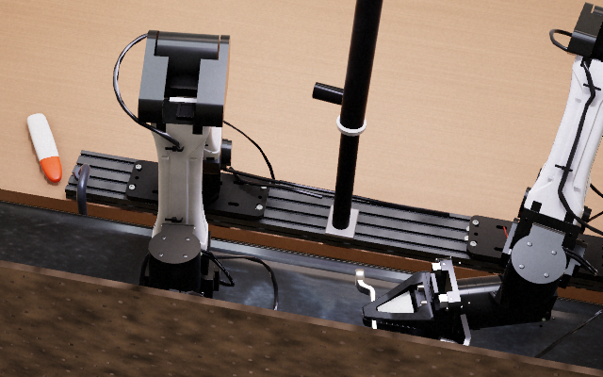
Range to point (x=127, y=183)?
156 cm
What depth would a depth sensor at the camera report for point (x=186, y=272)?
115 cm
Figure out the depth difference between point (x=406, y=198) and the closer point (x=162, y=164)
43 cm
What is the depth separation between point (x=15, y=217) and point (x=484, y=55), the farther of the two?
32 cm
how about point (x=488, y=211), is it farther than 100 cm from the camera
Yes
